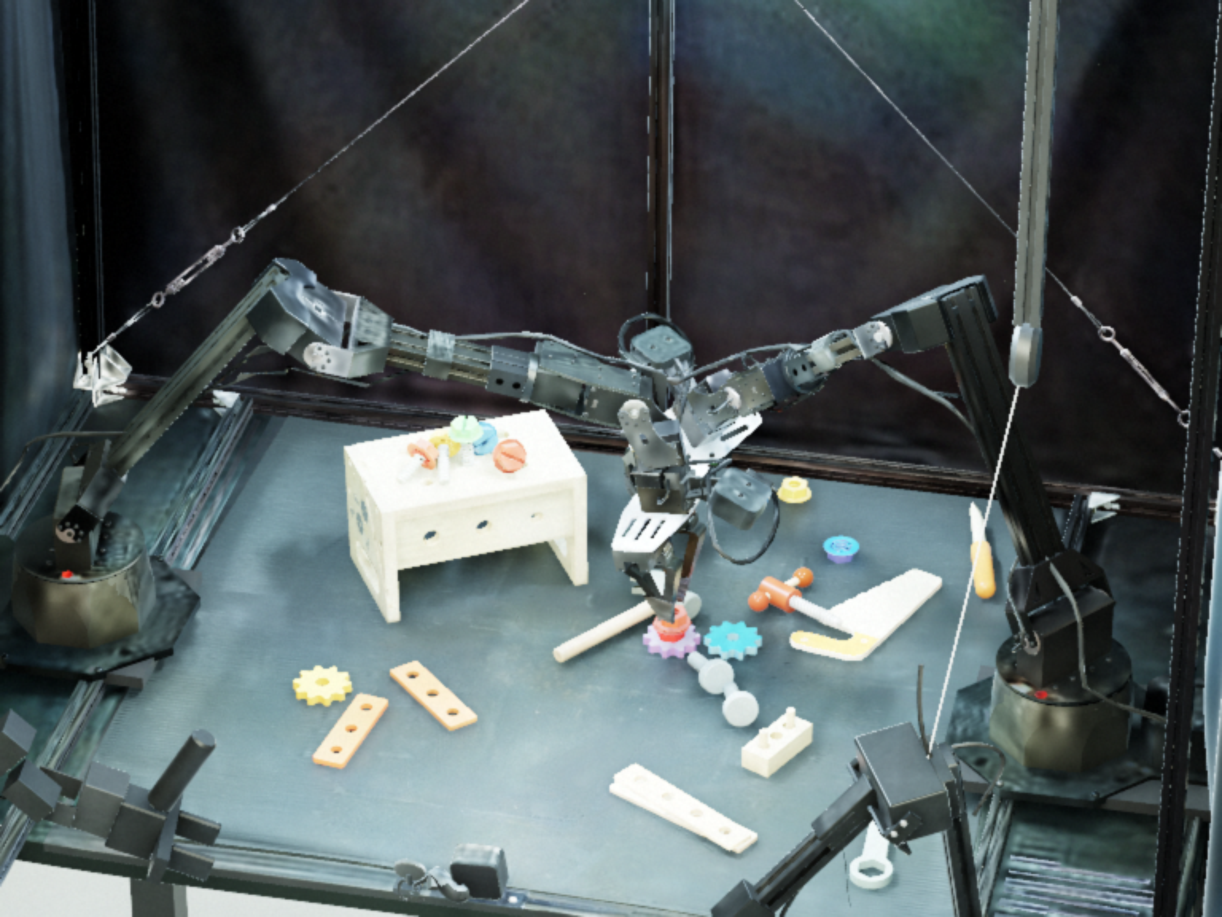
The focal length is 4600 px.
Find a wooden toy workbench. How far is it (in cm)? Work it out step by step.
Position in the image: (396, 527)
Edge pixels: (350, 537), (587, 493)
Span in the image = sqrt((587 - 350)^2 + (537 - 493)^2) = 241 px
Real span ≈ 24.1 cm
Depth = focal length * real span / span in the image = 4600 * 24.1 / 241 = 460.0 cm
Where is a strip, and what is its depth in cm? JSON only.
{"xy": [360, 702], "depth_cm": 429.7}
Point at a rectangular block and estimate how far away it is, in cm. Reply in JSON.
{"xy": [772, 747], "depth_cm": 421.2}
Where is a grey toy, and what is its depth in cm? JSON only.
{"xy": [716, 674], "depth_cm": 430.7}
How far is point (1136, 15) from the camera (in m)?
4.315
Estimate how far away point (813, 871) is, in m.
3.616
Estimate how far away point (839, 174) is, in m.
4.474
